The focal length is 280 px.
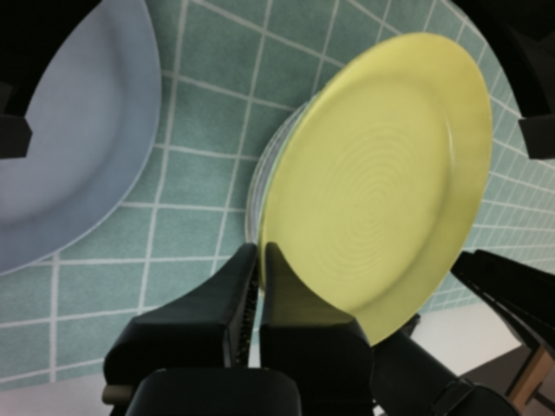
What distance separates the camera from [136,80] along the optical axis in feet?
0.457

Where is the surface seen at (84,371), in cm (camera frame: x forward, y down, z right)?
(19.5, 11.4, -13.4)

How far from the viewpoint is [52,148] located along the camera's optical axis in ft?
0.457

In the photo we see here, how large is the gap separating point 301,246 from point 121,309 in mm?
134

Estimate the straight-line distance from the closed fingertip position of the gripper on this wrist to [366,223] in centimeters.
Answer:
8.5

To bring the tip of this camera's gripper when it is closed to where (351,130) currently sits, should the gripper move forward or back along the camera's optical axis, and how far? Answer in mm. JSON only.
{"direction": "forward", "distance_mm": 22}

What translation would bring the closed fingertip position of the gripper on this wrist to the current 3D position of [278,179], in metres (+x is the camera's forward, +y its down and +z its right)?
(0.007, -0.037, 0.008)

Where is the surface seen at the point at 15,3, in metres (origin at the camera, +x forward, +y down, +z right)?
(0.013, -0.009, -0.012)

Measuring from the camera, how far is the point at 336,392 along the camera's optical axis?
62mm

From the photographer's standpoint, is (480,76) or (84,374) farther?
(84,374)

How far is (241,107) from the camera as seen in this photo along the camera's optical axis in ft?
0.598

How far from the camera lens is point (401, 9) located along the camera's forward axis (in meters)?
0.217

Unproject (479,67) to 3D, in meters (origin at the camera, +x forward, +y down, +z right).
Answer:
(0.291, -0.147, 0.211)

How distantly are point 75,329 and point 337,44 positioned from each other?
0.263m

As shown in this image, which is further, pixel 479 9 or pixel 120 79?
pixel 120 79

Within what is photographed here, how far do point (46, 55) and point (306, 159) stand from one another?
13.2 centimetres

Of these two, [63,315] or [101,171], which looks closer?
[101,171]

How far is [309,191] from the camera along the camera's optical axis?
0.149 meters

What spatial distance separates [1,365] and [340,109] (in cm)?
24.5

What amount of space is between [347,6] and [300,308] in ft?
0.691

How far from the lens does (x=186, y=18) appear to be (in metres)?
0.150

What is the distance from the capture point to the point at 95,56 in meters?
0.135

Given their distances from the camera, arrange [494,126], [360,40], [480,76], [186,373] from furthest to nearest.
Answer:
1. [494,126]
2. [360,40]
3. [480,76]
4. [186,373]

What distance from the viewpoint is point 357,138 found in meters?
0.155

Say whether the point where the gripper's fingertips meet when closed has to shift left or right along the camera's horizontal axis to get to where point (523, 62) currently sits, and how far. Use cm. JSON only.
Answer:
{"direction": "right", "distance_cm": 1.9}

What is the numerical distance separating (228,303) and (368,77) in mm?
131

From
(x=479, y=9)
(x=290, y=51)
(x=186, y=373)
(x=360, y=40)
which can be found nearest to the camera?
(x=479, y=9)
